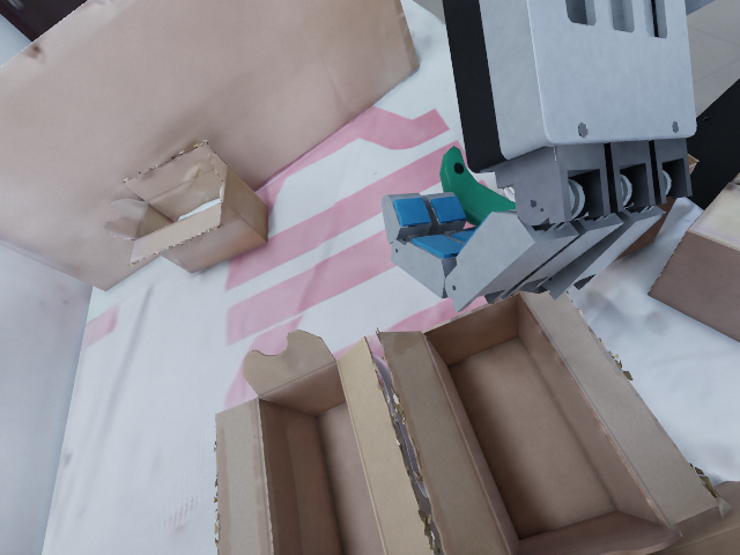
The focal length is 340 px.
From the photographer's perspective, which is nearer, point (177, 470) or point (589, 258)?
point (589, 258)

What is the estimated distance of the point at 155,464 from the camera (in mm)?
584

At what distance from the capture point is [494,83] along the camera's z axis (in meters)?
0.12

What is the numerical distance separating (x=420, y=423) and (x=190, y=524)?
44.5cm

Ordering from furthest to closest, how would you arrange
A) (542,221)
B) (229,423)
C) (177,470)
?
(177,470), (229,423), (542,221)

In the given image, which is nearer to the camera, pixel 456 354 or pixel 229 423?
pixel 229 423

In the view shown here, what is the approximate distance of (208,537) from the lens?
1.616 ft

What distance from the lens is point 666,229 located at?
1.533ft

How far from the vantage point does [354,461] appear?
466 millimetres

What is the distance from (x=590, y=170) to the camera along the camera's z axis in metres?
0.13

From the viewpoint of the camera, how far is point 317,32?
69.0cm

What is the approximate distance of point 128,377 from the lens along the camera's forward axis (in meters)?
0.71

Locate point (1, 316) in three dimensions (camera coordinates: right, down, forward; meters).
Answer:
(-0.746, 0.078, 0.697)

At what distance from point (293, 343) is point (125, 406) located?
518 millimetres

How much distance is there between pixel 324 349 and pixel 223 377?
1.080 feet

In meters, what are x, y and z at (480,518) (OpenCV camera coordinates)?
(0.086, 0.188, 0.269)

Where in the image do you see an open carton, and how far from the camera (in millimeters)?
(170, 241), 639 millimeters

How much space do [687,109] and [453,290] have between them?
12.7 cm
